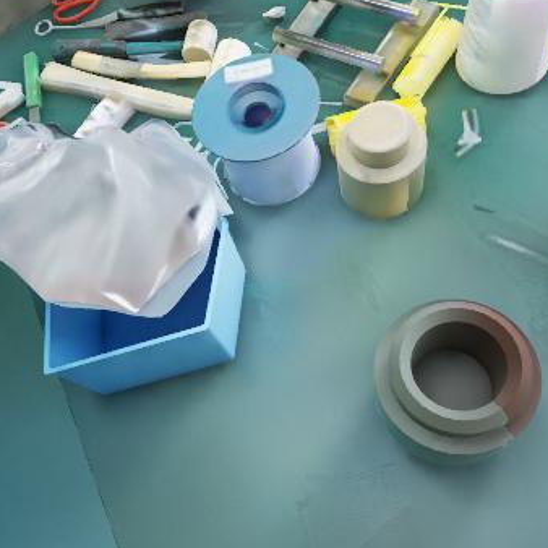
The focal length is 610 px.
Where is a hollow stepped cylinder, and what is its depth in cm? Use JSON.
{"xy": [443, 376], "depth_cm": 64.8}
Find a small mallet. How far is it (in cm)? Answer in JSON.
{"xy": [203, 51], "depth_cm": 93.1}
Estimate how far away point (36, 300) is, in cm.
87.6
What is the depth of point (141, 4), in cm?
105.3
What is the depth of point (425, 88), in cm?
82.7
